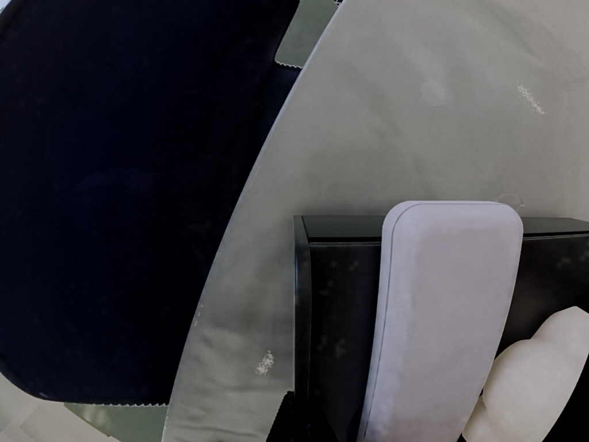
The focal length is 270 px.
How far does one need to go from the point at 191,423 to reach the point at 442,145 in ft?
1.001

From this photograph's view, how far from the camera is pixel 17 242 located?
10.0cm

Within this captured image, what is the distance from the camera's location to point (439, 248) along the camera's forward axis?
0.216ft

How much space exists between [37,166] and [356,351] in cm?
18.7

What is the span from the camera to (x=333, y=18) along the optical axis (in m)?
0.141

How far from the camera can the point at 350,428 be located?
100 mm

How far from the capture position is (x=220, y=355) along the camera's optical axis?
17.8 centimetres

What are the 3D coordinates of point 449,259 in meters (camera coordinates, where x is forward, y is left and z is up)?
(0.066, -0.042, -0.011)

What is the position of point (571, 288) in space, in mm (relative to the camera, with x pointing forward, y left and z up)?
(90, -148, -36)

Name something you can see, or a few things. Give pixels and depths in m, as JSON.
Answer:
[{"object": "white rounded rectangular block", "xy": [432, 309], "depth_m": 0.069}]

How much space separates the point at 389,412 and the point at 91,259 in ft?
0.686

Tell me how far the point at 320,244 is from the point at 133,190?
0.607 feet

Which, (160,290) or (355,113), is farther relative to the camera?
(160,290)

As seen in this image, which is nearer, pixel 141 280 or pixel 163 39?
pixel 163 39

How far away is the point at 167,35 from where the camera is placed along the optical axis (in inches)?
6.22

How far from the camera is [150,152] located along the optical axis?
0.683 ft

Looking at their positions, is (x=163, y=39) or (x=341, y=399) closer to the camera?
(x=341, y=399)

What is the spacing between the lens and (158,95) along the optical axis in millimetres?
187
